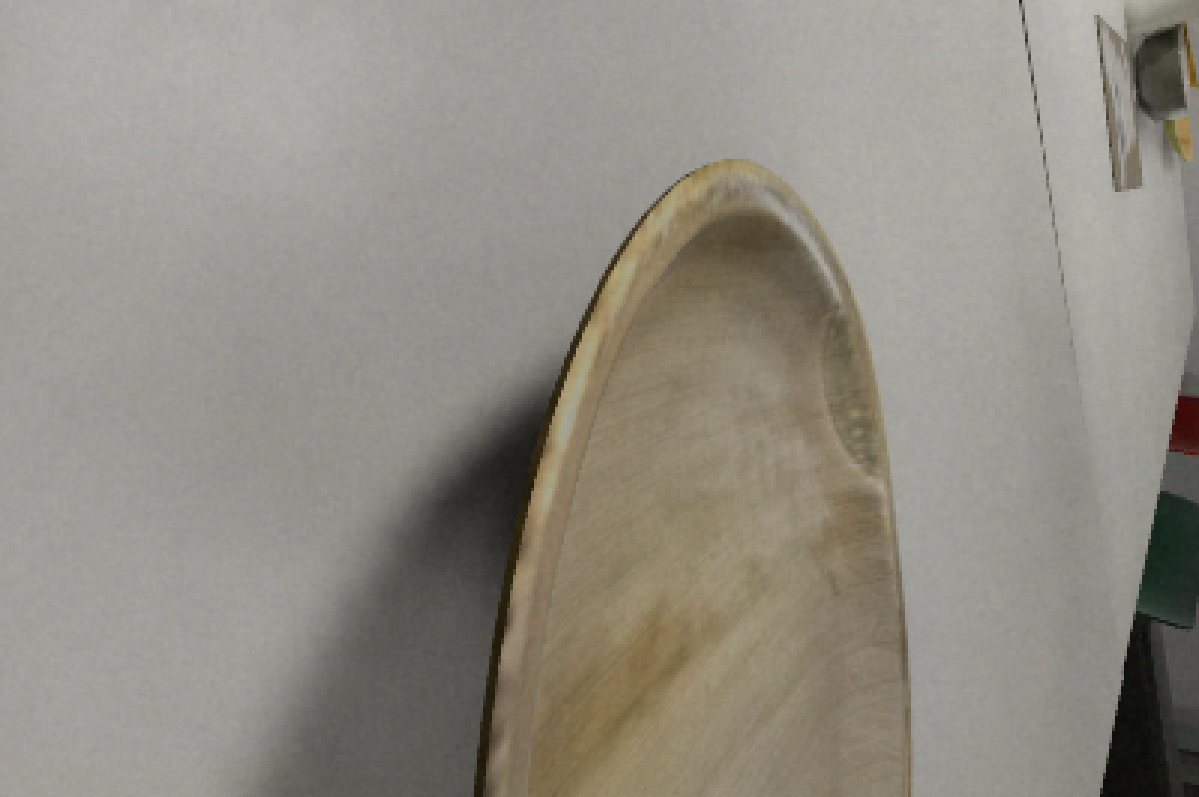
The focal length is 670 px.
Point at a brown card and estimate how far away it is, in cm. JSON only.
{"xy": [1119, 61], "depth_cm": 91.0}
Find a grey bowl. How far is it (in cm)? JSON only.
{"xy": [1170, 94], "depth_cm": 101.5}
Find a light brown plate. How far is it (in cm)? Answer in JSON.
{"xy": [648, 642], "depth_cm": 14.8}
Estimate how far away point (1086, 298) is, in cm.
66.7
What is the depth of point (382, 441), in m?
0.133
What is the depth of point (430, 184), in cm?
14.5
